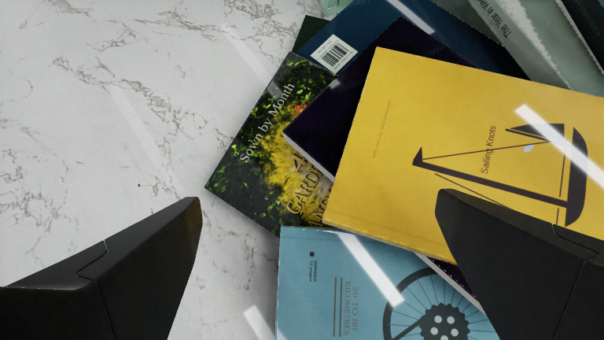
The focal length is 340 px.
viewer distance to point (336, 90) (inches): 11.0
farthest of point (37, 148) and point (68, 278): point (37, 148)
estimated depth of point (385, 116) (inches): 10.0
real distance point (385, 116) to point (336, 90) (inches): 1.9
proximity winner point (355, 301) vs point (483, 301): point (483, 301)
